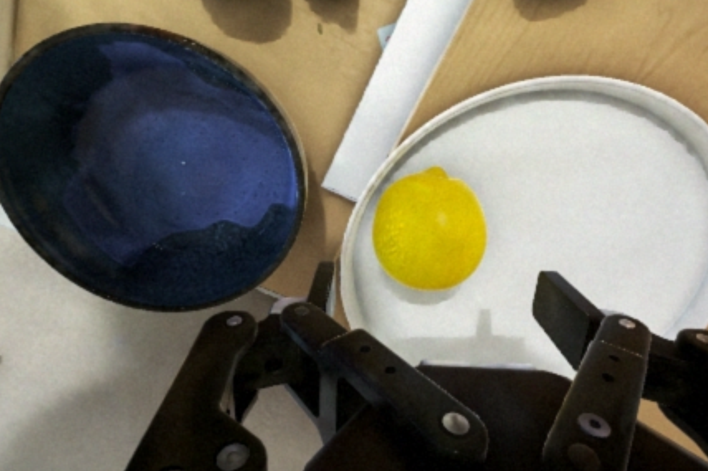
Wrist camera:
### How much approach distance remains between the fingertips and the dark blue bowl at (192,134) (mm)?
116 mm

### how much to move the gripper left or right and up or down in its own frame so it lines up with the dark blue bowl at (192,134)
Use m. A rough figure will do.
0.16 m left, then 0.05 m up

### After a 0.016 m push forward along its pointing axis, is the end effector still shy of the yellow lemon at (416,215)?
yes

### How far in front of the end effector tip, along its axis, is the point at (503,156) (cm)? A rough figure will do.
8 cm

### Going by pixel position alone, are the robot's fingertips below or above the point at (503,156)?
below

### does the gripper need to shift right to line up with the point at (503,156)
yes

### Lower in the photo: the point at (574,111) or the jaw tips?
the jaw tips

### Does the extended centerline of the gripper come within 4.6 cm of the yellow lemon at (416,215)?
yes

